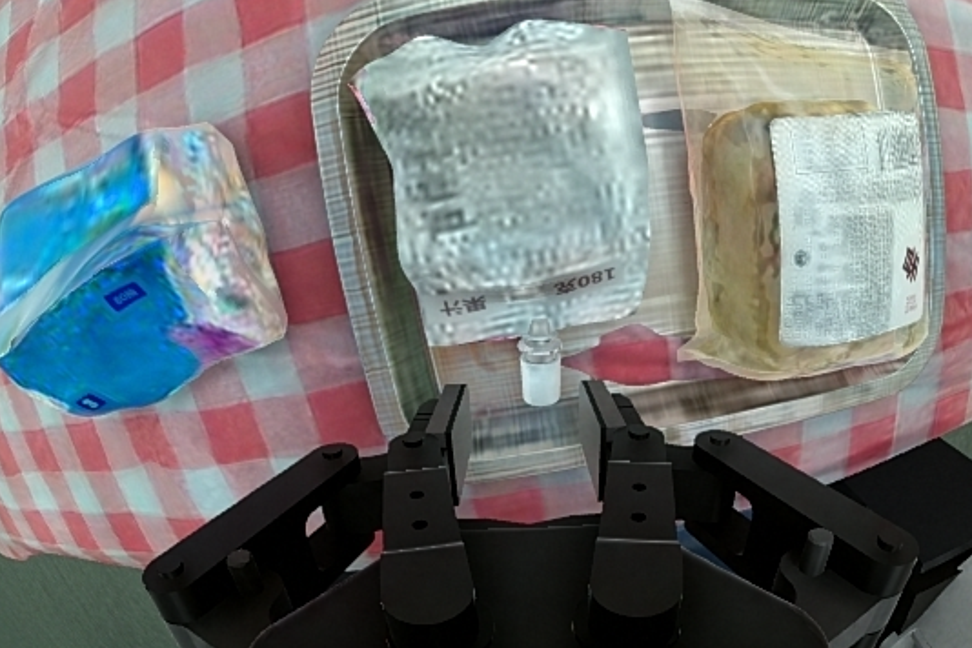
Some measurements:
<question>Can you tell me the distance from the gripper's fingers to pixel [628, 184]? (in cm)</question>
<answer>8.1 centimeters</answer>
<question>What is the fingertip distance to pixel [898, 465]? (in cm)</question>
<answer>40.8 centimeters</answer>
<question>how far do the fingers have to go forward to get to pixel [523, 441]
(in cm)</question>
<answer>3.6 centimeters</answer>
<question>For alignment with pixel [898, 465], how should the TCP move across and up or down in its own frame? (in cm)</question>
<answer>Right by 34.1 centimeters / down by 14.8 centimeters</answer>
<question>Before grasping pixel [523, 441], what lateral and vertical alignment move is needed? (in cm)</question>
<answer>Left by 0.0 centimeters / down by 2.7 centimeters</answer>
